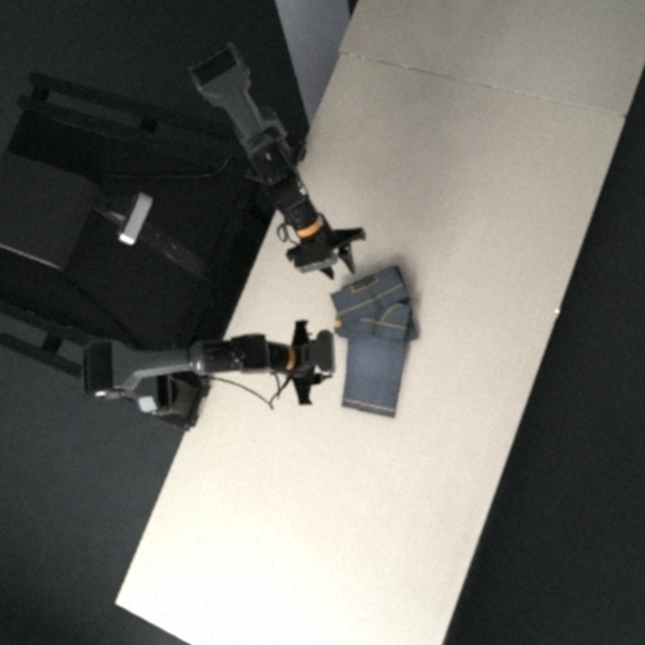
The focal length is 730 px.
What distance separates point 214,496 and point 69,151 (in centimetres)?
97.6

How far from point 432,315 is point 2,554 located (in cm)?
183.7

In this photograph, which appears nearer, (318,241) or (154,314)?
(318,241)

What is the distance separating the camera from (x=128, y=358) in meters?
1.227

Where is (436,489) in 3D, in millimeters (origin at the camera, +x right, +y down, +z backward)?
(234, 342, -1508)

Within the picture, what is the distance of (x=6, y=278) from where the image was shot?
1863 millimetres

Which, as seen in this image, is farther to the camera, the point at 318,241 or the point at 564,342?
the point at 564,342

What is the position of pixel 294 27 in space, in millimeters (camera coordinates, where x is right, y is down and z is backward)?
(-77, -800, -1958)

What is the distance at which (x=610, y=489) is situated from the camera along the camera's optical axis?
6.959 ft

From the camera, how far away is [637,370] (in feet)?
7.111

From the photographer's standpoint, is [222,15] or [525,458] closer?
[525,458]

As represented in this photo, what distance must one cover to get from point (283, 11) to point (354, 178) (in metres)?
0.618

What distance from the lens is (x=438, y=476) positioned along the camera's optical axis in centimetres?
151.3

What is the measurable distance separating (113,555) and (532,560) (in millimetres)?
1336

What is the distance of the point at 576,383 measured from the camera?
2.200 metres

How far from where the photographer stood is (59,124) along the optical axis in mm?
1923

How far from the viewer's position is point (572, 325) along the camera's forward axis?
2.237 m

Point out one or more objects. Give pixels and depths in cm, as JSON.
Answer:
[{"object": "denim trousers", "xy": [369, 326], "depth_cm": 157.1}]
